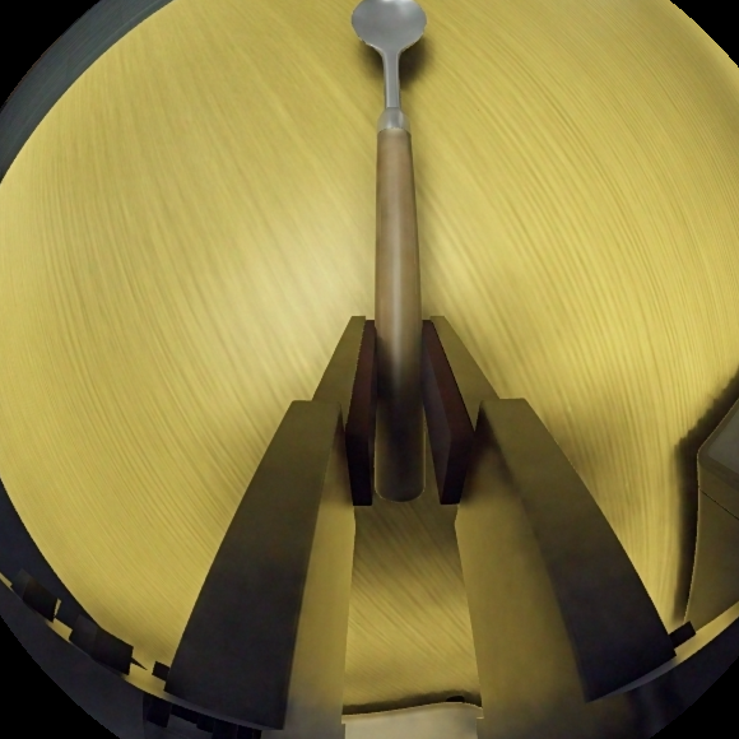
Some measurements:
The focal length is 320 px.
front-most of pixel 47,412, the wooden handled utensil at 395,333:
wooden handled utensil at 395,333
range to pixel 338,278 (cm):
10.0
pixel 495,361 distance from lens (cm):
10.1
pixel 284,250/pixel 414,695 farther from lens:
pixel 414,695
Euclidean the wooden handled utensil at 395,333–pixel 284,250 (cm):
5.5
pixel 642,125 z distance from camera (cm):
8.0
pixel 324,128 camera range (cm):
9.2
